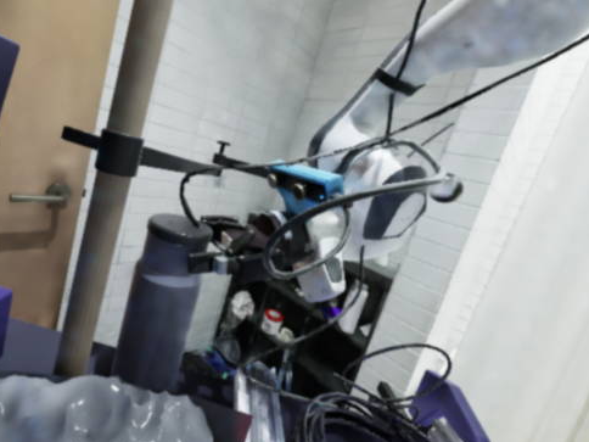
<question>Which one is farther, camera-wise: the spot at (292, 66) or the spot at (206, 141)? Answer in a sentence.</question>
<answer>Between the spot at (292, 66) and the spot at (206, 141), the one lying at greater depth is the spot at (292, 66).</answer>
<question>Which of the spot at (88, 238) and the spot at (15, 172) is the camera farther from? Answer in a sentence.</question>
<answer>Of the spot at (88, 238) and the spot at (15, 172), the one sitting further away is the spot at (15, 172).</answer>
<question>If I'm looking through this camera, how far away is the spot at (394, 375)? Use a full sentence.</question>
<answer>The distance between the camera and the spot at (394, 375) comes out to 119.4 cm.</answer>
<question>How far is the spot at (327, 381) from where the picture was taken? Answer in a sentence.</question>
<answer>By my estimate, the spot at (327, 381) is 138.9 cm from the camera.</answer>
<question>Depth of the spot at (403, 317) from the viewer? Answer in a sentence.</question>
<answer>Measured from the camera, the spot at (403, 317) is 117.7 cm away.</answer>
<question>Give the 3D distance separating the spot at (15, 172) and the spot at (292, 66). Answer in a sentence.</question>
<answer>The 3D distance between the spot at (15, 172) and the spot at (292, 66) comes to 135.8 cm.</answer>
